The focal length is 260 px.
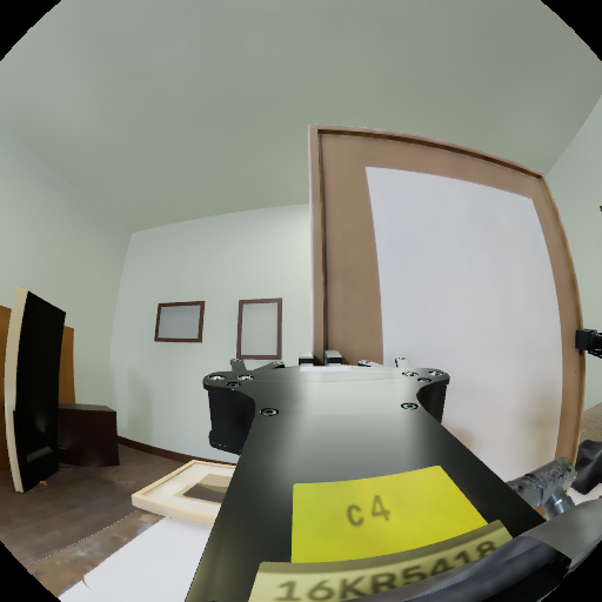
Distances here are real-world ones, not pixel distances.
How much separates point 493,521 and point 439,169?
9.27 inches

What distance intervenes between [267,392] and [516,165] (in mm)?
311

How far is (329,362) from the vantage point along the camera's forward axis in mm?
136

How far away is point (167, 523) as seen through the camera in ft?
0.72

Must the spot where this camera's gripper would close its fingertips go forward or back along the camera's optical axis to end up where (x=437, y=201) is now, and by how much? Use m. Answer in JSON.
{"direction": "forward", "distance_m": 0.023}

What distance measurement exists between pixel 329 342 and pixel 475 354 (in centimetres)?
10.5

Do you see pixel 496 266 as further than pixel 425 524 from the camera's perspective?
Yes

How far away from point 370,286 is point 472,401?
0.360 ft

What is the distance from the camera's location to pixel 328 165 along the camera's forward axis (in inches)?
7.18

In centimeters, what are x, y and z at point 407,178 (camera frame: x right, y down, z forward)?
(8.4, -9.7, 18.2)

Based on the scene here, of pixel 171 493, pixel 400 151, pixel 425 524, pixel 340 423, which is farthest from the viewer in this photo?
pixel 171 493

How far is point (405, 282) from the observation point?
0.539ft

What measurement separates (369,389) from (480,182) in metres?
0.22

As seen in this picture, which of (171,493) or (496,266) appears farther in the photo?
(171,493)

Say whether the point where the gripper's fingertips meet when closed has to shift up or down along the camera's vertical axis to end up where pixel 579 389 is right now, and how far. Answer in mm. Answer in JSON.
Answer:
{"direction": "down", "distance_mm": 49}

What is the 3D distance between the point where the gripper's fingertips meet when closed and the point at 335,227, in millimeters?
90

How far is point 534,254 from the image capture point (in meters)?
0.17

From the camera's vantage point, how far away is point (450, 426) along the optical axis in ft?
0.48

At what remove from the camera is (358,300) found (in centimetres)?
16.2

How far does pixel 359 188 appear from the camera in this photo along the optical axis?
0.18m

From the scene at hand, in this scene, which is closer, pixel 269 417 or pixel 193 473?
pixel 269 417

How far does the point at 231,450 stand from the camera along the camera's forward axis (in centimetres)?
7.8

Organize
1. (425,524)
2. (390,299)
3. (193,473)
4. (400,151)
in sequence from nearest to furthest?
(425,524) < (390,299) < (400,151) < (193,473)

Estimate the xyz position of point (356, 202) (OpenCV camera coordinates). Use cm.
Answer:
(3.9, -6.9, 17.6)

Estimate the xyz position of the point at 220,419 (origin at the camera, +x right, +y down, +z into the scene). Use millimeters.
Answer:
(-27, 39, 79)

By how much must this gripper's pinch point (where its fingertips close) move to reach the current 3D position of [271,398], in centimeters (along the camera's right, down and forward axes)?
(-1.9, -1.1, -8.4)

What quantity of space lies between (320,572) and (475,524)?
0.02 metres
